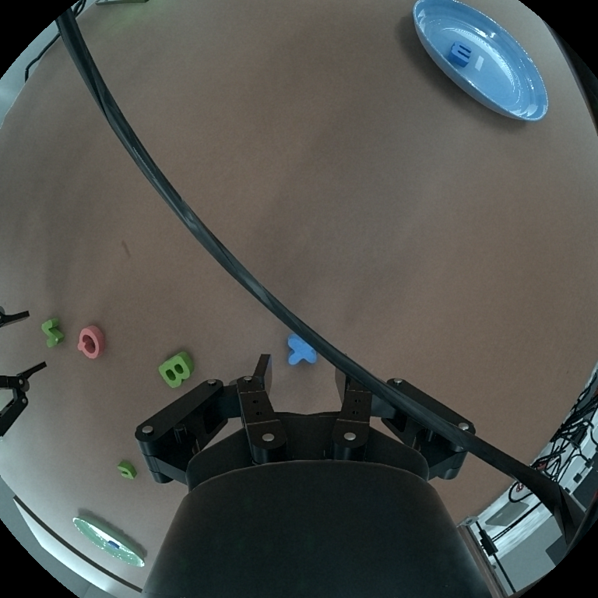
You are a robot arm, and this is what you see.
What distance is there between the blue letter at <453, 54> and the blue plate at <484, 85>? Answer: 5.1cm
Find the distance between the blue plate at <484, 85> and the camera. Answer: 16.2cm
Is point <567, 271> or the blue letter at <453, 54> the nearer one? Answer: the blue letter at <453, 54>
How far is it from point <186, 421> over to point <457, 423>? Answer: 11.2cm
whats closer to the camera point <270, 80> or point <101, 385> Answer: point <270, 80>
